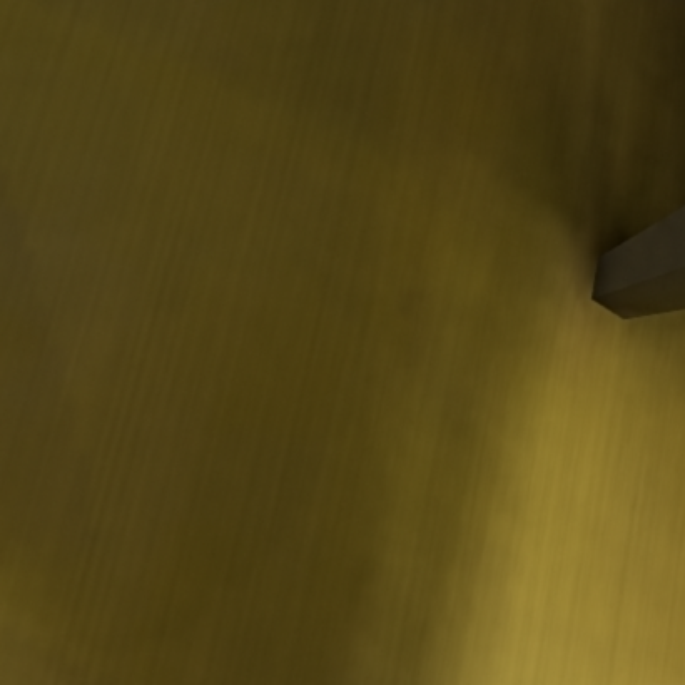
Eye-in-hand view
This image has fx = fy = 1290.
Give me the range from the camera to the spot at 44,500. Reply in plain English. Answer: 259 mm.
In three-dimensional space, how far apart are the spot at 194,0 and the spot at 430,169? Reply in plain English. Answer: Around 76 mm.
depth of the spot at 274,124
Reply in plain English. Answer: 322 mm.
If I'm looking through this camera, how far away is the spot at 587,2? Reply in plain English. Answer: Depth: 407 mm.
